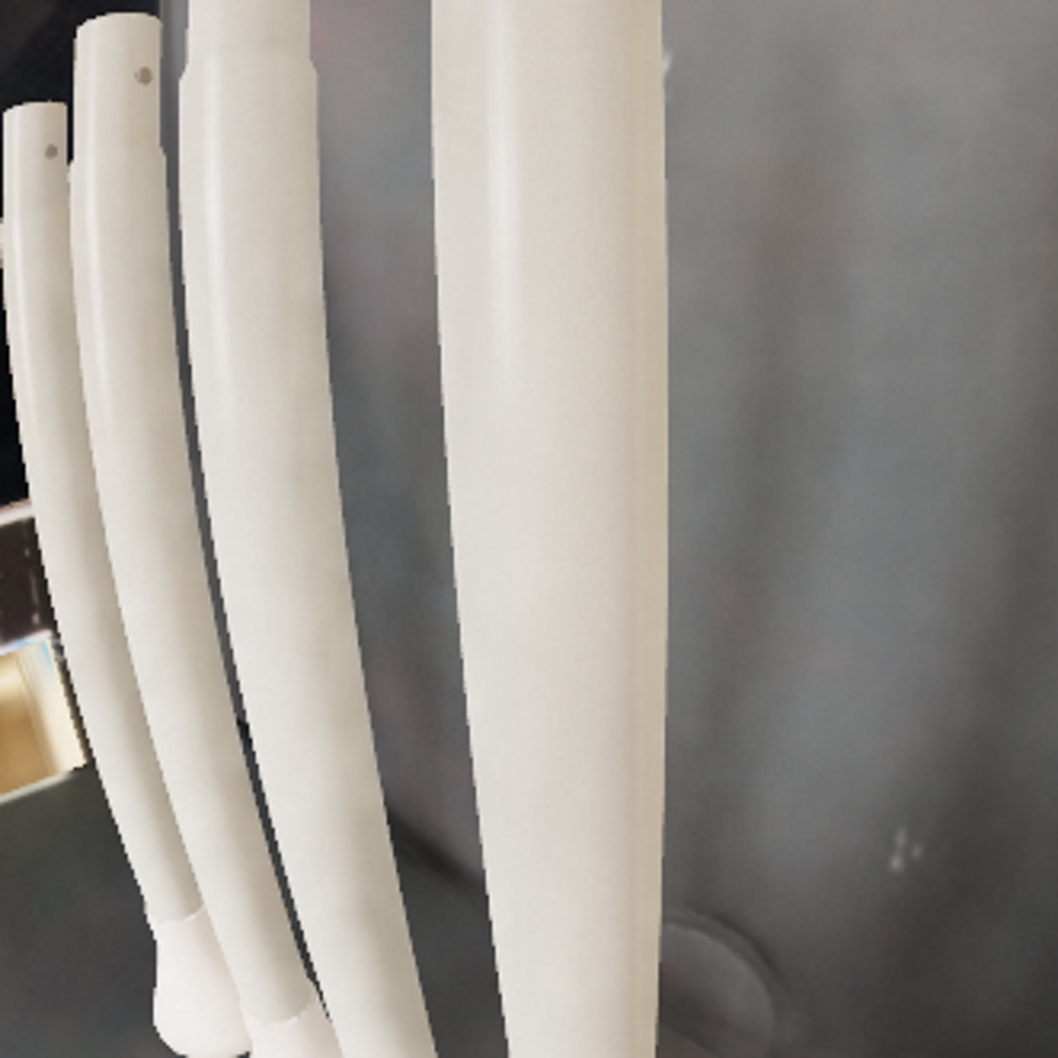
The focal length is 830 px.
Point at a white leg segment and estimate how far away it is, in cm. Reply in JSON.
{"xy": [532, 365], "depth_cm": 8.4}
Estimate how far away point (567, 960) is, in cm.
11.3
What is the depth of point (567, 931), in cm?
11.1
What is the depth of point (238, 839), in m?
0.24
